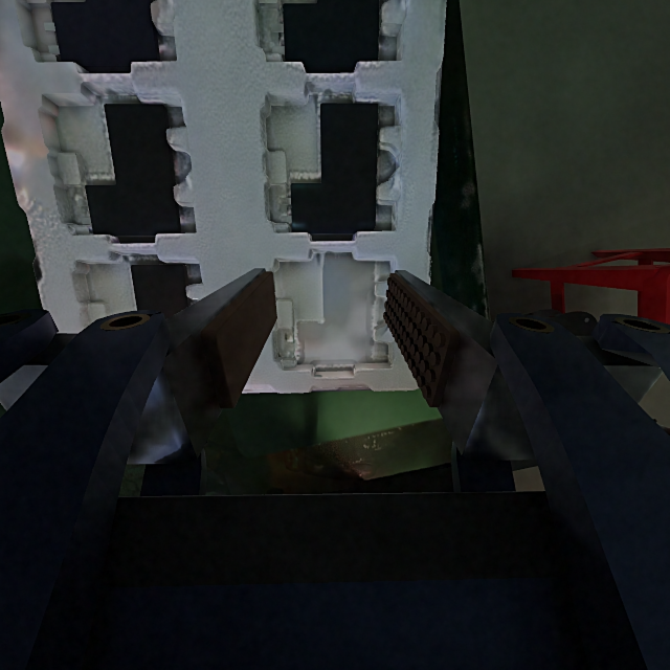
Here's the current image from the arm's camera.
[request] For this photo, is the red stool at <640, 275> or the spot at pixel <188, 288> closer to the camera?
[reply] The spot at pixel <188, 288>
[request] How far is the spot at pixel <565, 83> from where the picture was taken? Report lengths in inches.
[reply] 35.9 inches
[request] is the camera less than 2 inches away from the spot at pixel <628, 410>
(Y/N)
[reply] Y
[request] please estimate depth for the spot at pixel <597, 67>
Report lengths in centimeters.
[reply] 90.3 centimeters
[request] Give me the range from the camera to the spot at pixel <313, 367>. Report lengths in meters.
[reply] 0.188 meters
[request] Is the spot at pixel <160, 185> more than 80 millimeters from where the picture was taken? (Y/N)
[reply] Y
